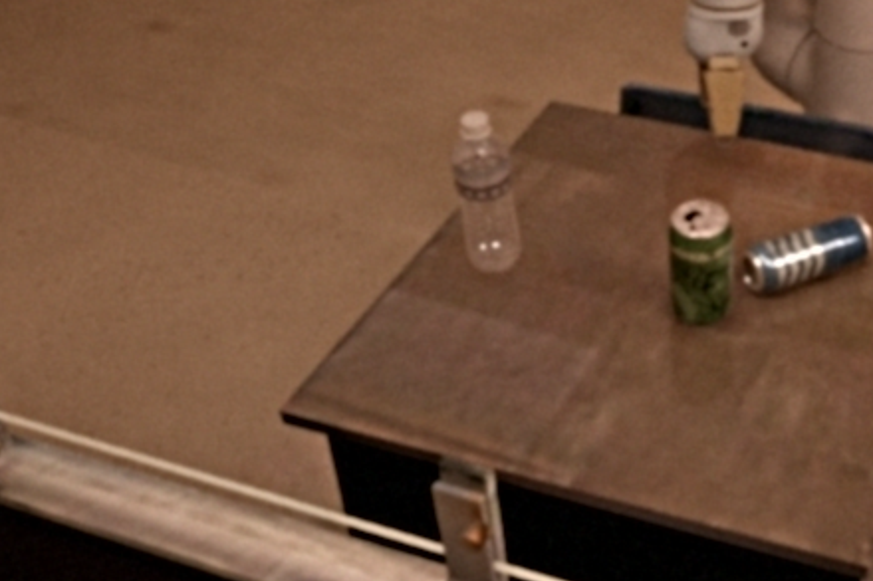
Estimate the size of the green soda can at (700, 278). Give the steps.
Actual size: about 13.1 cm
Endpoints: (700, 202), (700, 327)
Size in pixels = 327 - 202 = 125 px
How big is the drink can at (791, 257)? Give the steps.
Actual size: about 13.9 cm
Endpoints: (744, 273), (868, 233)
Size in pixels = sqrt((868 - 744)^2 + (273 - 233)^2) = 130 px
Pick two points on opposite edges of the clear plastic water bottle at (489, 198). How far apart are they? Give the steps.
Actual size: about 5.5 cm
Endpoints: (460, 203), (511, 195)
Size in pixels = sqrt((511 - 460)^2 + (203 - 195)^2) = 52 px
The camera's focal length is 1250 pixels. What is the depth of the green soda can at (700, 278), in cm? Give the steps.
Depth = focal length * actual size / size in pixels = 1250 * 13.1 / 125 = 131.0 cm
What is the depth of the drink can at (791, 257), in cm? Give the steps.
Depth = focal length * actual size / size in pixels = 1250 * 13.9 / 130 = 133.7 cm
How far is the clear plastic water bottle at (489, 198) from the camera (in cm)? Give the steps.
Depth = focal length * actual size / size in pixels = 1250 * 5.5 / 52 = 132.2 cm
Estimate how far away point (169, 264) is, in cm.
278.4
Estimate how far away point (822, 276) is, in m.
1.36
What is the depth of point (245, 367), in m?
2.52
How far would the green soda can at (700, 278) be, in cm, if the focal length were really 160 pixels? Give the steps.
Depth = focal length * actual size / size in pixels = 160 * 13.1 / 125 = 16.8 cm
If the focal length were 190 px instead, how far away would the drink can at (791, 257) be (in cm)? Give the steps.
Depth = focal length * actual size / size in pixels = 190 * 13.9 / 130 = 20.3 cm
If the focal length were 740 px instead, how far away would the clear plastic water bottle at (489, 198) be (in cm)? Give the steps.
Depth = focal length * actual size / size in pixels = 740 * 5.5 / 52 = 78.3 cm
